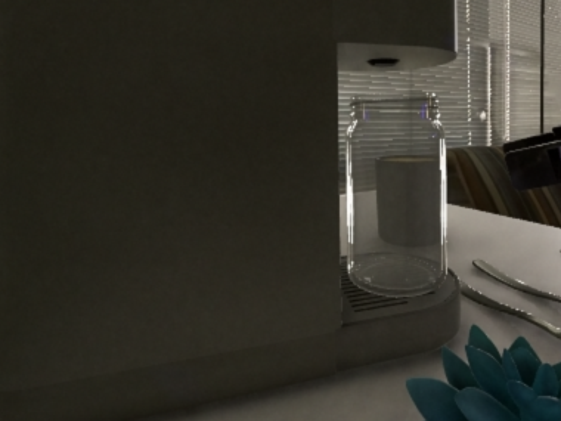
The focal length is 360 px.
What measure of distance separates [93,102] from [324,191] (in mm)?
122

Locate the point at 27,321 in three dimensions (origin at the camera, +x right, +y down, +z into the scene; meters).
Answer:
(-0.108, 0.042, 0.210)

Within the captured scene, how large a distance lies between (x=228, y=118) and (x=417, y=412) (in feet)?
0.59

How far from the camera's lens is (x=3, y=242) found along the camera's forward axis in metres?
0.20

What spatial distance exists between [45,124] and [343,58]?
169mm

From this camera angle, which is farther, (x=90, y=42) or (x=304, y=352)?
(x=304, y=352)

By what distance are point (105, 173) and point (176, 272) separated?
60mm

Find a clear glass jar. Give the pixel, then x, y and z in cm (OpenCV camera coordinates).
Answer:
(399,260), at (8.1, 2.9, 23.5)

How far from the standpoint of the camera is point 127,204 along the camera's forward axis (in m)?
0.20

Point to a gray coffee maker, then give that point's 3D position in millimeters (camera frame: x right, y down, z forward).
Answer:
(217, 166), at (-29, -27, 197)

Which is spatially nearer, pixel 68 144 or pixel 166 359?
pixel 68 144

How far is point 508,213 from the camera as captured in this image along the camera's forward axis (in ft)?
2.43

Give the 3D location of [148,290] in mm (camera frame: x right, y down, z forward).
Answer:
(-59, 33, 210)

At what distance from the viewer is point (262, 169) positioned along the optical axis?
0.653ft

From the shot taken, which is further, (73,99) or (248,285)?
(248,285)

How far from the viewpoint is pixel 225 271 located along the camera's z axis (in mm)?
211

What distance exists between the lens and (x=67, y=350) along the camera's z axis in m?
0.21

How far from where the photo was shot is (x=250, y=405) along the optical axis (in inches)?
8.88

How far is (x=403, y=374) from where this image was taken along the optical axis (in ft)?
0.74
